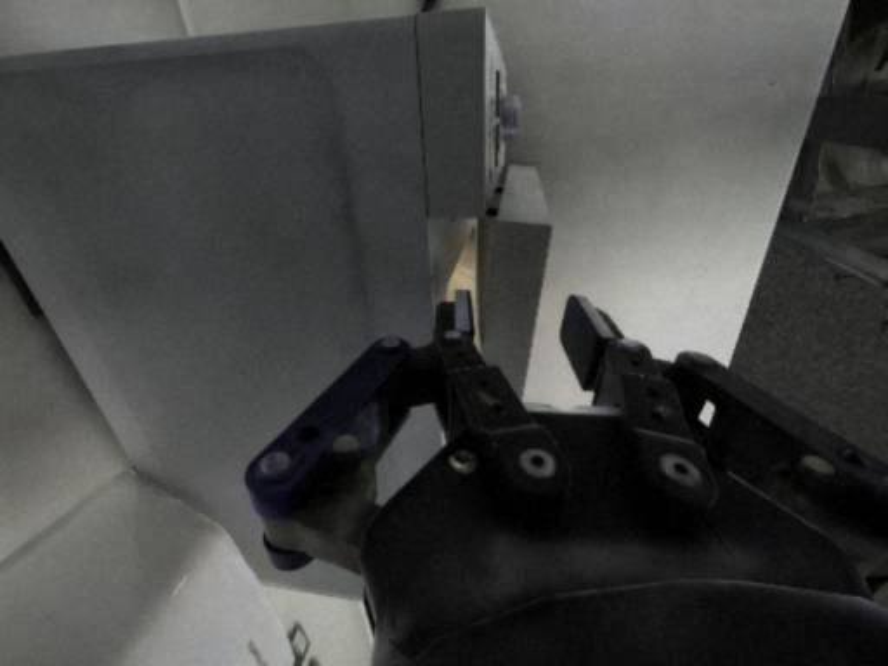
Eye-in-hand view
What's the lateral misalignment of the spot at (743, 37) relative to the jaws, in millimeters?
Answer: 210 millimeters to the right
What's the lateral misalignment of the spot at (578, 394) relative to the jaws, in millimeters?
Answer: 140 millimeters to the right
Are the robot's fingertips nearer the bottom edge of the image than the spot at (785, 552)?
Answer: no
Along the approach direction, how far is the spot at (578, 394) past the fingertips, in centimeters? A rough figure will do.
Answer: 26 centimeters
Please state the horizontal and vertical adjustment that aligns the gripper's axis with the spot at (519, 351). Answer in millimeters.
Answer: 9 millimeters to the right and 39 millimeters down
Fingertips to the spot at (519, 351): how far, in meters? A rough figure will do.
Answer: 0.05 meters
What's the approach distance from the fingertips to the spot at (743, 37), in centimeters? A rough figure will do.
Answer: 26 centimeters
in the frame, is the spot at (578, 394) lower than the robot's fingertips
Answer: yes
